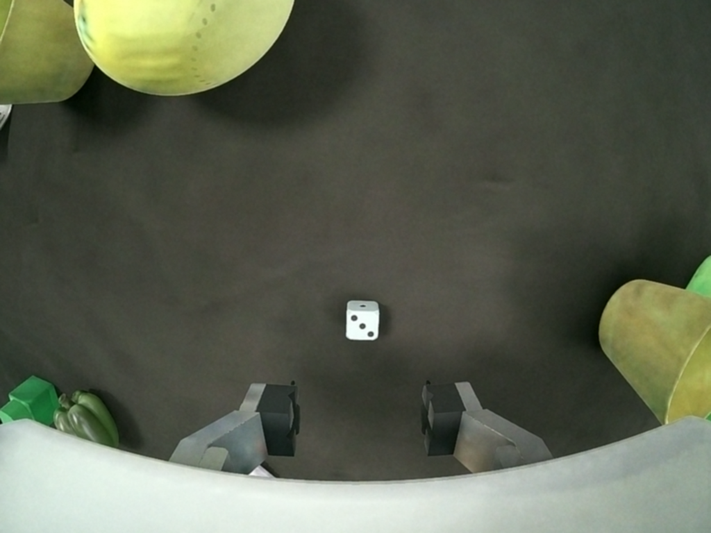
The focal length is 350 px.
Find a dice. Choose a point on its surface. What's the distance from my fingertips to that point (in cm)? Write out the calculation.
Where the fingertips would meet: pixel (360, 402), depth ≈ 10.8 cm
Dice: pixel (364, 323), depth ≈ 16.6 cm
Ahead = object depth − fingertip depth = 16.6 − 10.8 = 5.8 cm
Right of the fingertips ≈ 0.3 cm
Down from the fingertips ≈ -1.7 cm
Straight-line distance = √(ahead² + right² + down²) = √(5.8² + 0.3² + (-1.7)²) = 6.1 cm
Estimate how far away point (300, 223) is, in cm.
17.0
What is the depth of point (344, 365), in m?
0.191
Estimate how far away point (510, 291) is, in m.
0.179
